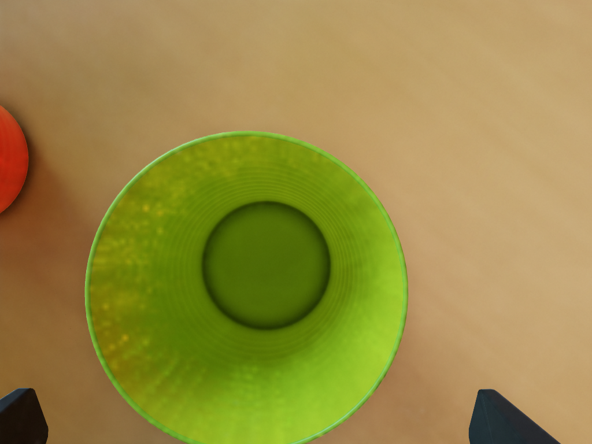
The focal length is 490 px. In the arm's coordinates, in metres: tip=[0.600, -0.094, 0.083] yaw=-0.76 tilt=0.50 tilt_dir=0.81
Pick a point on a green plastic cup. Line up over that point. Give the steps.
Green plastic cup: at (306, 255)
Where the gripper would land: (275, 321)
Offset right in the picture ≈ 0.012 m
Offset up in the picture ≈ 0.027 m
Picture right, in the arm's axes = (cos(yaw), sin(yaw)) = (cos(-0.76), sin(-0.76)) = (0.725, -0.689)
Picture up, in the arm's axes = (-sin(yaw), cos(yaw)) = (0.689, 0.725)
Move = offset right * picture right + offset up * picture up = 0.012 * (0.725, -0.689) + 0.027 * (0.689, 0.725) = (0.027, 0.011) m
Goal = tip + move = (0.600, -0.094) + (0.027, 0.011) = (0.627, -0.083) m
Distance to move = sqrt(0.027^2 + 0.011^2) = 0.029 m
Lined up before the move (within 0.02 m)? 0.029 >= 0.02, so no
